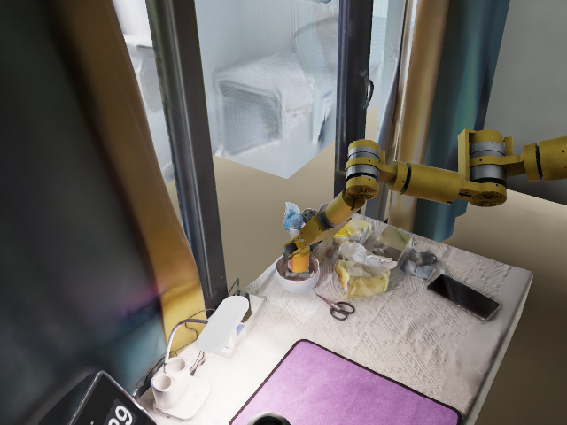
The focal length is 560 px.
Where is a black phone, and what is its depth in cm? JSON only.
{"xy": [448, 290], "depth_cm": 142.2}
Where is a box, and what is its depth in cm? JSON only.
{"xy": [390, 235], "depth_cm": 151.0}
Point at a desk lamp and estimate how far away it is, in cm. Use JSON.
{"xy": [171, 377], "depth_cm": 115.4}
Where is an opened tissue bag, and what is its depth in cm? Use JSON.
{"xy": [349, 255], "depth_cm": 146.3}
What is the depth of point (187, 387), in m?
1.199
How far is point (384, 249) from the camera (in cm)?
149.4
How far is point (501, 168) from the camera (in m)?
1.114
